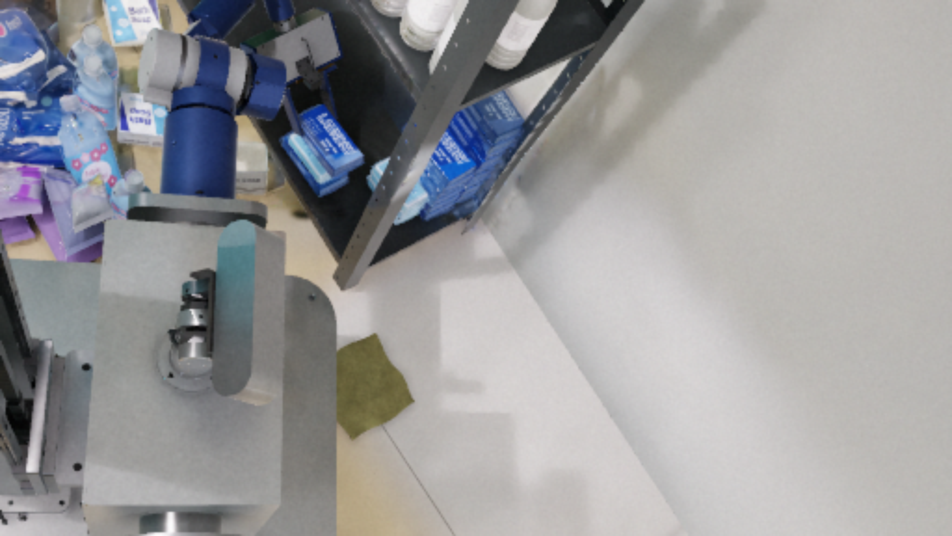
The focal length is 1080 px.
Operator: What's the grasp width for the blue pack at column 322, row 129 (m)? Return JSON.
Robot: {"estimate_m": 0.07}
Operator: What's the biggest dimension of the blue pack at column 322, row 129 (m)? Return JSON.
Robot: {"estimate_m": 0.13}
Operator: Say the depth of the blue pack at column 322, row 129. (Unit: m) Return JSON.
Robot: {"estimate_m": 1.86}
